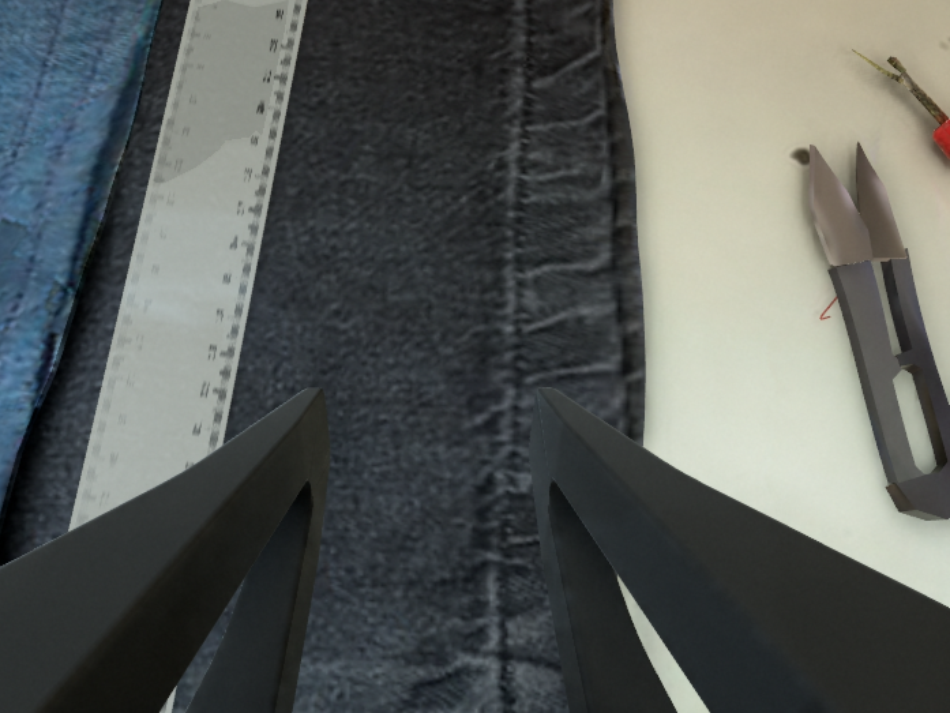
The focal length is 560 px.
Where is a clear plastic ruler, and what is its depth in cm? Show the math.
Pixel: (209, 246)
Opposite edges: (140, 217), (260, 244)
Apparent span = √((260 − 140)² + (244 − 217)²) = 123 px
Real span ≈ 3.4 cm
Distance = focal length × real span ÷ apparent span = 560 × 3.4 ÷ 123 = 15.5 cm
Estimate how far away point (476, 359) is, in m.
0.149
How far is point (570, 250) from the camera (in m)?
0.155
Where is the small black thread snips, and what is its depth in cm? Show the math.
Pixel: (878, 226)
Opposite edges: (848, 193), (938, 520)
Apparent span = √((938 − 848)² + (520 − 193)²) = 339 px
Real span ≈ 9.1 cm
Distance = focal length × real span ÷ apparent span = 560 × 9.1 ÷ 339 = 15.0 cm
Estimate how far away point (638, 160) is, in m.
0.164
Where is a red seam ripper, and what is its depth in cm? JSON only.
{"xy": [931, 107], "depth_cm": 16.3}
